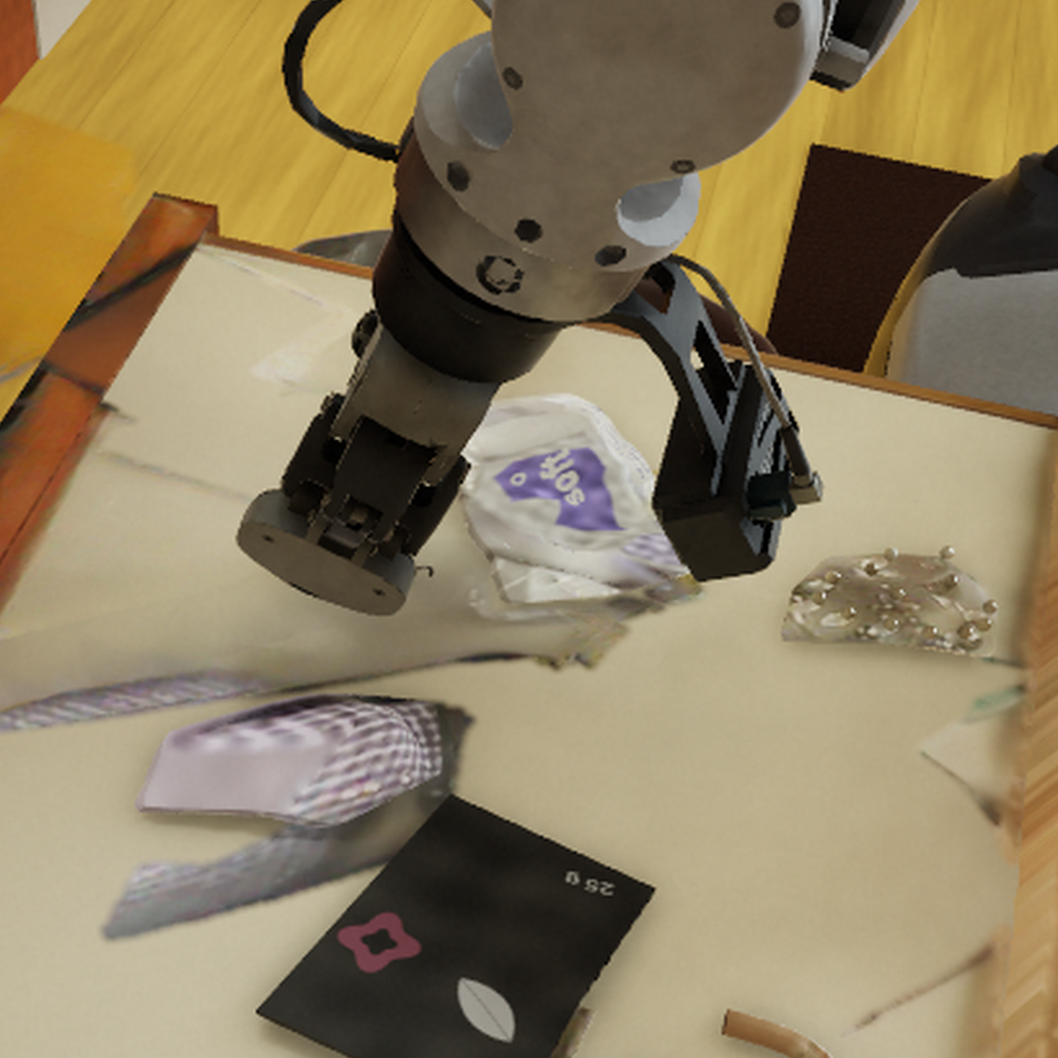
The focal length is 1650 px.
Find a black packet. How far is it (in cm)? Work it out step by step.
Position in the image: (451, 950)
Edges: (361, 892), (570, 1021)
Apparent size = √((570 − 361)² + (1021 − 892)²) = 246 px
Actual size ≈ 7.4 cm
Distance from the camera = focal length × actual size / apparent size = 1650 × 7.4 / 246 = 49.6 cm
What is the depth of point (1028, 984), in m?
0.494
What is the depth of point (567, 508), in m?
0.623
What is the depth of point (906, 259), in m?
1.900
